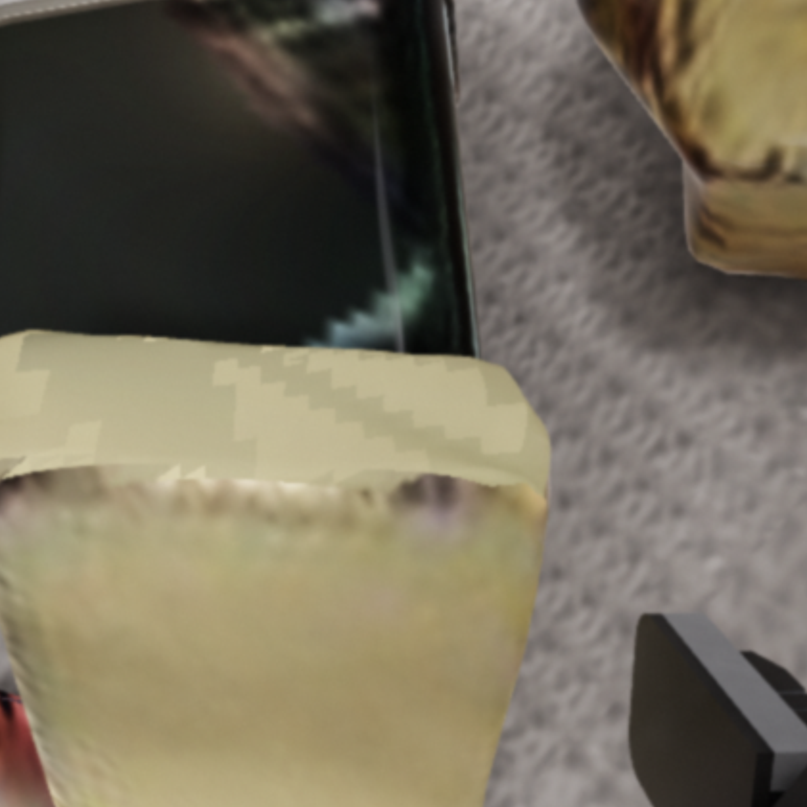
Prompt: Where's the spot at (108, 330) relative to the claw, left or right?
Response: Left

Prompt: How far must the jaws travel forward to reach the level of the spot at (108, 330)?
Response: 1.5 inches

